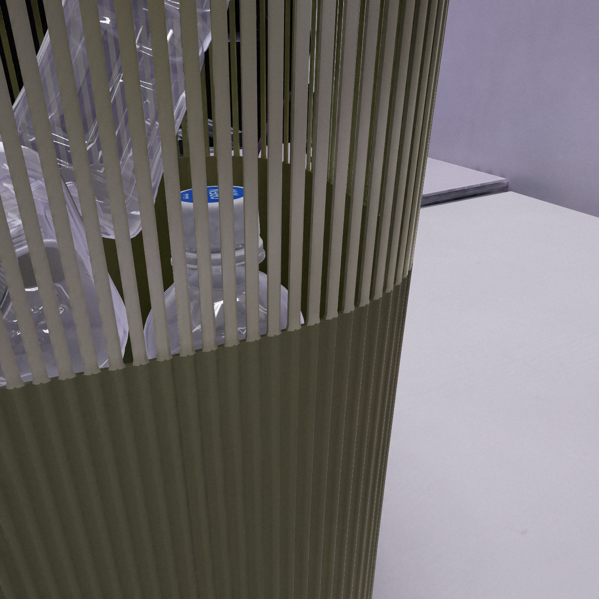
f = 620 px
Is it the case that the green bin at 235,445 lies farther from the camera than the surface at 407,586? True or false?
False.
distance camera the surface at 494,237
792 mm.
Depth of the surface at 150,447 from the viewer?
152 mm.
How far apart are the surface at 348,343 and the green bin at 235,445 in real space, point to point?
40 mm.
